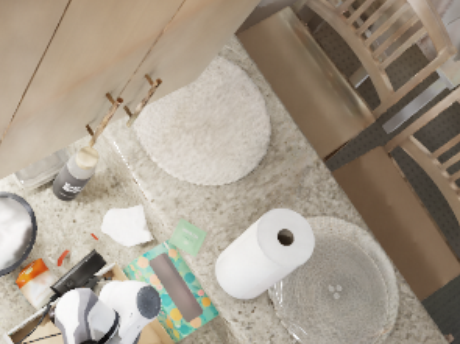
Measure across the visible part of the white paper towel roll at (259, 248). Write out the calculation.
True size ~ 14.2 cm
Edges: (246, 230), (282, 278)
Size in the image = sqrt((282 - 246)**2 + (278 - 230)**2) = 60 px
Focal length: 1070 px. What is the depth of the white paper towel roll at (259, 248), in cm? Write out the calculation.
Depth = focal length * true size / size in the image = 1070 * 14.2 / 60 = 253.2 cm
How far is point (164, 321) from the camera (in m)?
2.625
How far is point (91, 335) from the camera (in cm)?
208.3
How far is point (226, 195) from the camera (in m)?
2.753
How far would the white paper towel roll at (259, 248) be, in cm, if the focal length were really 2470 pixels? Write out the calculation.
Depth = focal length * true size / size in the image = 2470 * 14.2 / 60 = 584.6 cm
